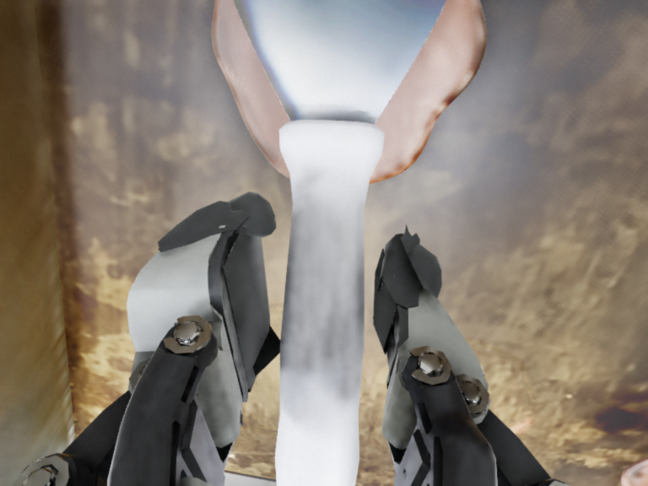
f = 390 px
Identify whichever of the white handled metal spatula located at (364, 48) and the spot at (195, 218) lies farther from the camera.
white handled metal spatula located at (364, 48)
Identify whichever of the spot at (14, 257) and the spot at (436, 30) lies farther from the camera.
spot at (14, 257)
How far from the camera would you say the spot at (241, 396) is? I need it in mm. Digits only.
110
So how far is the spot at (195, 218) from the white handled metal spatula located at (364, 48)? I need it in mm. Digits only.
80
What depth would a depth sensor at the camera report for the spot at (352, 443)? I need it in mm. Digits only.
119
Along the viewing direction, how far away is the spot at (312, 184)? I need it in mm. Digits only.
118
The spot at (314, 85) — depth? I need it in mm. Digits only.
127
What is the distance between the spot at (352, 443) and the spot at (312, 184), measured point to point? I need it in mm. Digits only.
79
